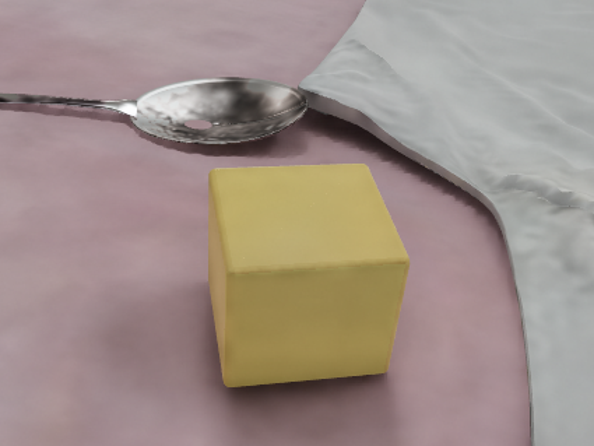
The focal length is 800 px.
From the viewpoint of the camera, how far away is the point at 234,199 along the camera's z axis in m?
0.165

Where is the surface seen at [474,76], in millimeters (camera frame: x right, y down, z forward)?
(63, -52, 284)

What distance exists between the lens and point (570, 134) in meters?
0.257

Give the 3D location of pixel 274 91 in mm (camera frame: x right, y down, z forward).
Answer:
(-7, -42, 257)

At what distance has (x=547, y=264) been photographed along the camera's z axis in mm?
201

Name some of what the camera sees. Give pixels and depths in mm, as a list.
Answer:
- yellow block [340, 274]: 152 mm
- metal spoon [239, 118]: 254 mm

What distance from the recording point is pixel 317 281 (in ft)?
0.498

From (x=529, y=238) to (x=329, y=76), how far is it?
91 mm

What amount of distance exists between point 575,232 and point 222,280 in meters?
0.101

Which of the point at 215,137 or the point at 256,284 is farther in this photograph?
the point at 215,137

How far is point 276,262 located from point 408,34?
190 millimetres

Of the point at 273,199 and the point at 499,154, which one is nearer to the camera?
the point at 273,199

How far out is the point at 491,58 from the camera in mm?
306

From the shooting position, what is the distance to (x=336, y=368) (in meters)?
0.167

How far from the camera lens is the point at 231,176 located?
0.172 m

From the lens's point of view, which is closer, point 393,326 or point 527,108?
point 393,326

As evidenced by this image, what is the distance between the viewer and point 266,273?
0.148 m

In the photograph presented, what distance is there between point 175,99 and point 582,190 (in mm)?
127
